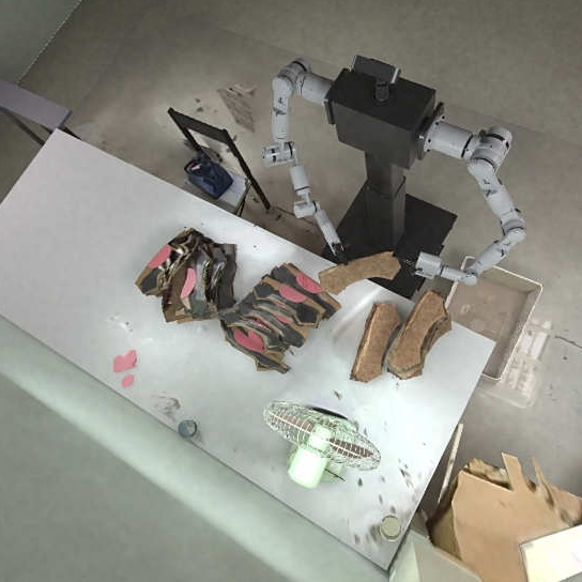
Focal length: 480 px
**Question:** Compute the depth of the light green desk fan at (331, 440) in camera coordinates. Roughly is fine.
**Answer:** about 5 ft

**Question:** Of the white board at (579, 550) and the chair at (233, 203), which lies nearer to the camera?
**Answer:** the white board

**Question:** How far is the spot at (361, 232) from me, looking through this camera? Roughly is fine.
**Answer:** about 9 ft

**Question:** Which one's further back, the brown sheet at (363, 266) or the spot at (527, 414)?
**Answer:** the spot at (527, 414)

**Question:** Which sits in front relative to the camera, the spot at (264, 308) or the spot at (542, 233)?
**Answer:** the spot at (264, 308)

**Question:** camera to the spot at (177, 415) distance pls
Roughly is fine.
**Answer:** about 7 ft

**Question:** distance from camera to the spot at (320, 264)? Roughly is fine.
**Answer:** about 7 ft

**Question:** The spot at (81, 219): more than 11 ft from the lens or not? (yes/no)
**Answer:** no

